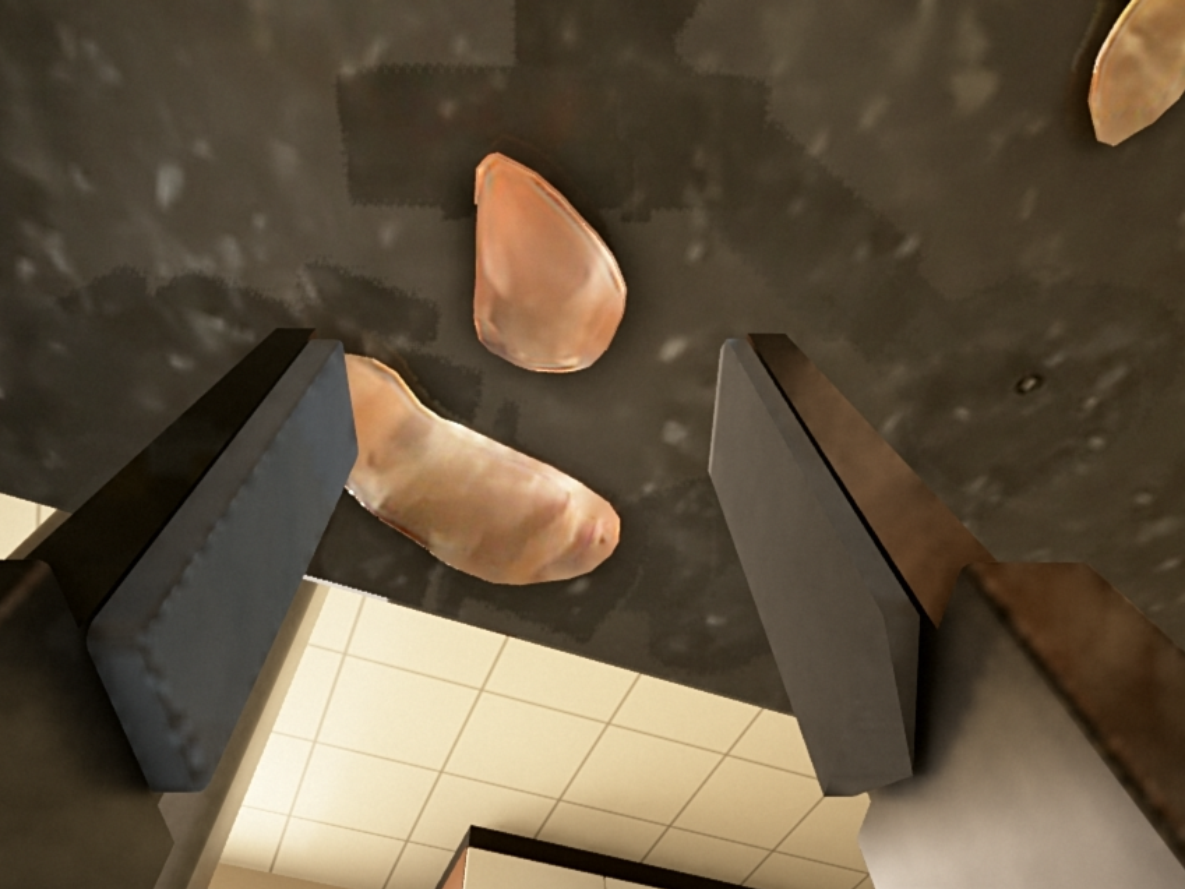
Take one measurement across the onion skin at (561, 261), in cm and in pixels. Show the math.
Physical size ≈ 2.3 cm
Endpoints: (475, 261), (615, 261)
Apparent size = 615 − 475 = 140 px
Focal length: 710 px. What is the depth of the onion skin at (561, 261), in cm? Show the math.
Depth = focal length × physical size / apparent size = 710 × 2.3 / 140 = 11.7 cm
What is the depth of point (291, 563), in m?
0.060
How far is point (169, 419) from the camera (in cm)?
14.6
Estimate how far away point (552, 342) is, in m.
0.127
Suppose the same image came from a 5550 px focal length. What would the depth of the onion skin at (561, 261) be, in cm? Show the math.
Depth = focal length × physical size / apparent size = 5550 × 2.3 / 140 = 91.2 cm
